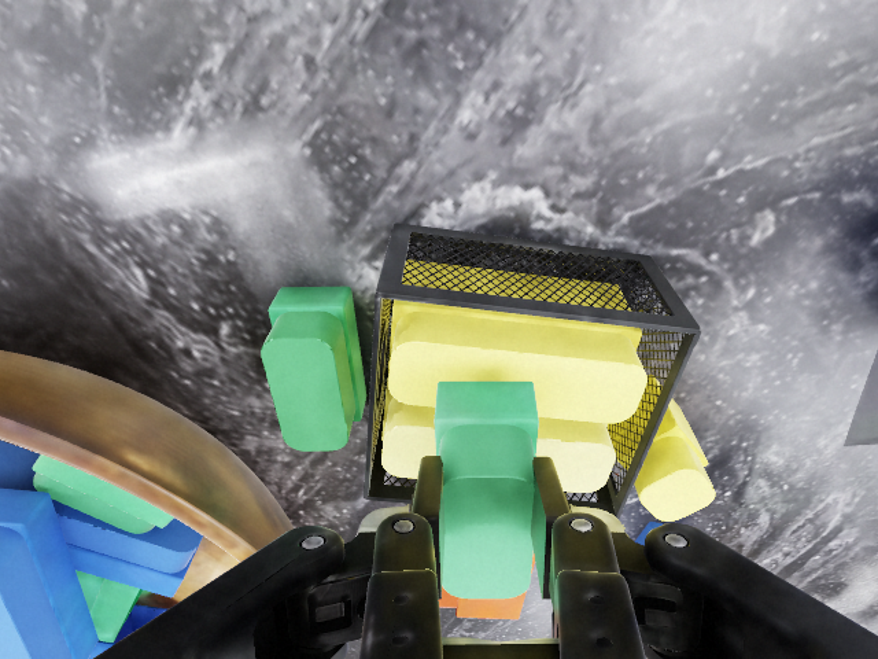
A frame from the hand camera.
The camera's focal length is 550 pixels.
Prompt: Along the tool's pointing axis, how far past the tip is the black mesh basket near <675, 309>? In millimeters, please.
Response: about 40 mm

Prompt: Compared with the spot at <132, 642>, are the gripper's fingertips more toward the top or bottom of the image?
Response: top

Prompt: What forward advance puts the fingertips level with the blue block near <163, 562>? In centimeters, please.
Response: about 10.6 cm

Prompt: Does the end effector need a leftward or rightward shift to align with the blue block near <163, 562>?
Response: left

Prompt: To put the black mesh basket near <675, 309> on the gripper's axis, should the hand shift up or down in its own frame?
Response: up

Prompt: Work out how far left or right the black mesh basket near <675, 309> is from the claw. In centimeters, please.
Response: right: 6.8 cm

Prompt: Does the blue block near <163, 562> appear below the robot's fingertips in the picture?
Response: yes

